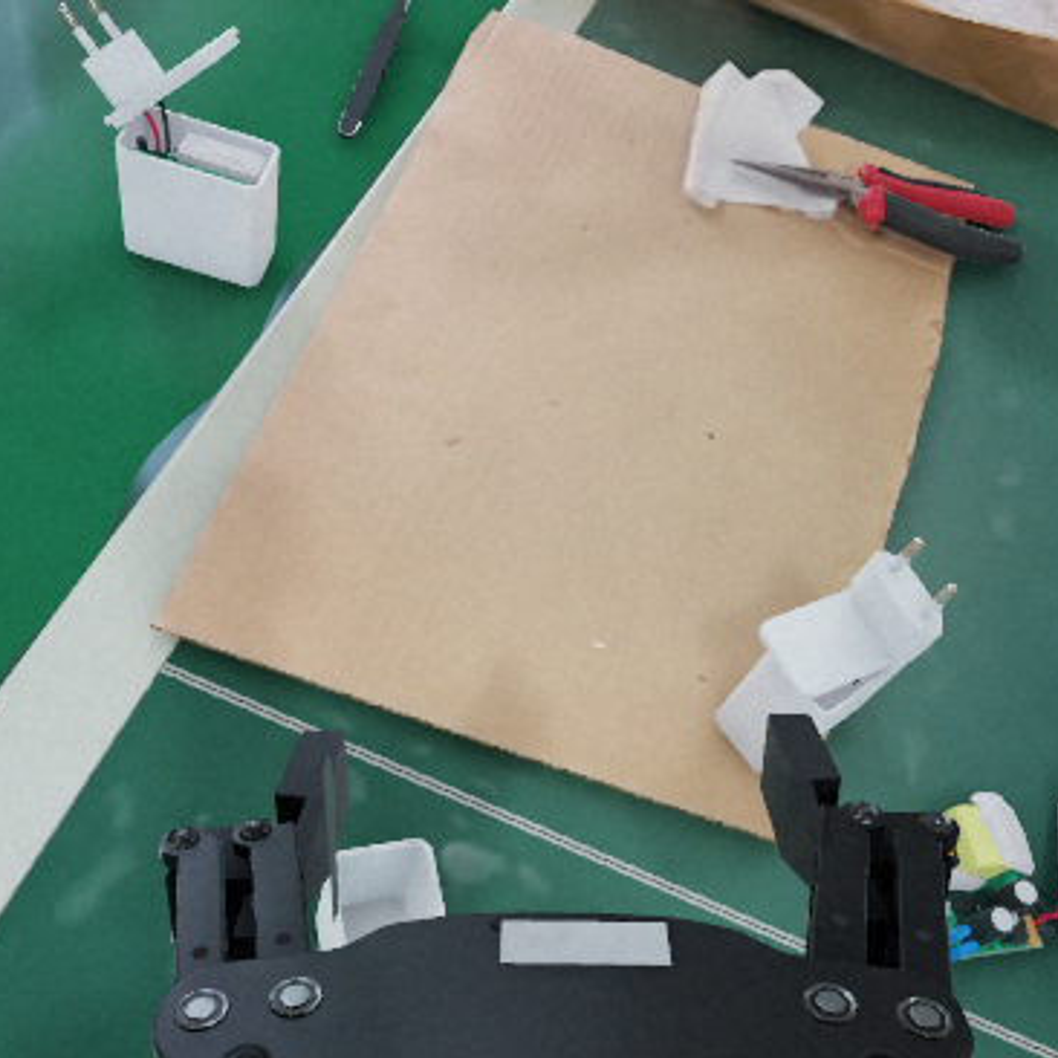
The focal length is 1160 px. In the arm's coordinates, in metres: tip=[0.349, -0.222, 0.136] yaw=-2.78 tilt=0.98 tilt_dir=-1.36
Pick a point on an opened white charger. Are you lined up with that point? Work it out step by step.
Opened white charger: at (984, 886)
Spot straight below the gripper: (408, 996)
Error right in the image ≈ 0.208 m
Error up in the image ≈ 0.046 m
Image right, in the arm's axes = (cos(yaw), sin(yaw)) = (cos(-2.78), sin(-2.78)) = (-0.935, -0.354)
Image up, in the arm's axes = (-sin(yaw), cos(yaw)) = (0.354, -0.935)
Move = error right × image right + error up × image up = 0.208 × (-0.935, -0.354) + 0.046 × (0.354, -0.935) = (-0.178, -0.117) m
New position = tip + move = (0.349, -0.222) + (-0.178, -0.117) = (0.171, -0.339) m
Distance to move = √((-0.178)² + (-0.117)²) = 0.213 m
Lined up (within 0.02 m)? 0.213 ≥ 0.02, so no
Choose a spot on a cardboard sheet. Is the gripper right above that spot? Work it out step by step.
Cardboard sheet: at (550, 507)
Spot straight below the gripper: (408, 996)
Error right in the image ≈ 0.046 m
Error up in the image ≈ 0.190 m
Image right, in the arm's axes = (cos(yaw), sin(yaw)) = (cos(-2.78), sin(-2.78)) = (-0.935, -0.354)
Image up, in the arm's axes = (-sin(yaw), cos(yaw)) = (0.354, -0.935)
Move = error right × image right + error up × image up = 0.046 × (-0.935, -0.354) + 0.190 × (0.354, -0.935) = (0.024, -0.194) m
New position = tip + move = (0.349, -0.222) + (0.024, -0.194) = (0.373, -0.416) m
Distance to move = √(0.024² + (-0.194)²) = 0.195 m
Lined up (within 0.02 m)? 0.195 ≥ 0.02, so no
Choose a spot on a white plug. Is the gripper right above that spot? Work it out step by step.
White plug: at (828, 654)
Spot straight below the gripper: (408, 996)
Error right in the image ≈ 0.126 m
Error up in the image ≈ 0.102 m
Image right, in the arm's axes = (cos(yaw), sin(yaw)) = (cos(-2.78), sin(-2.78)) = (-0.935, -0.354)
Image up, in the arm's axes = (-sin(yaw), cos(yaw)) = (0.354, -0.935)
Move = error right × image right + error up × image up = 0.126 × (-0.935, -0.354) + 0.102 × (0.354, -0.935) = (-0.082, -0.140) m
New position = tip + move = (0.349, -0.222) + (-0.082, -0.140) = (0.267, -0.362) m
Distance to move = √((-0.082)² + (-0.140)²) = 0.162 m
Lined up (within 0.02 m)? 0.162 ≥ 0.02, so no
